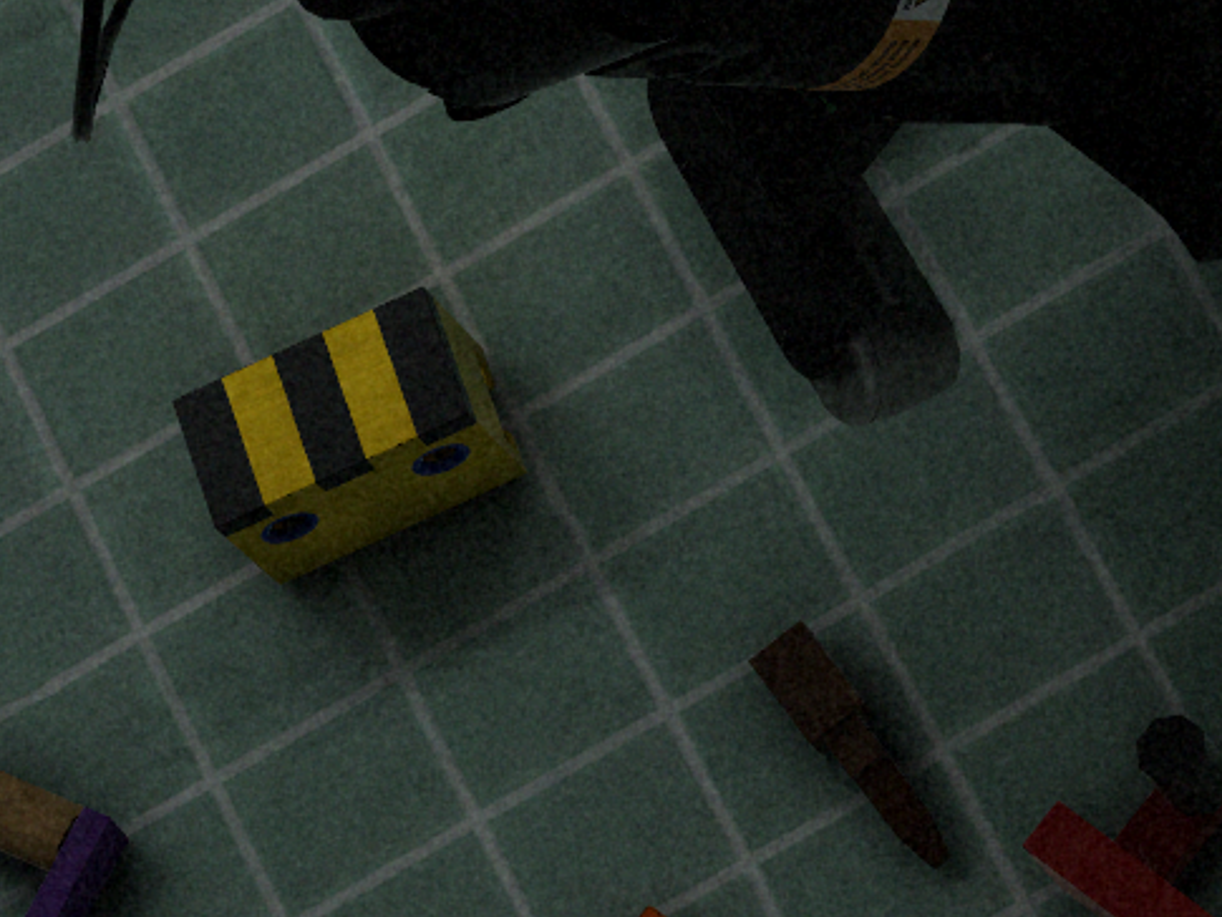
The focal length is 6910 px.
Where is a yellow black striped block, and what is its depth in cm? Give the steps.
Pixel: (326, 406)
Edge pixels: (206, 501), (490, 372)
Size in the image = sqrt((490 - 206)^2 + (501 - 372)^2) = 312 px
True size: about 6.9 cm
Depth = focal length * true size / size in the image = 6910 * 6.9 / 312 = 152.8 cm
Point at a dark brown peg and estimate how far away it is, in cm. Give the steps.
Pixel: (865, 762)
Edge pixels: (775, 640), (943, 863)
Size in the image = sqrt((943 - 775)^2 + (863 - 640)^2) = 279 px
True size: about 5.9 cm
Depth = focal length * true size / size in the image = 6910 * 5.9 / 279 = 146.1 cm
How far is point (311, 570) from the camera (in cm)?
149.8
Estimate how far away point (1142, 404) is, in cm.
145.6
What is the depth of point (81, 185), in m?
1.545
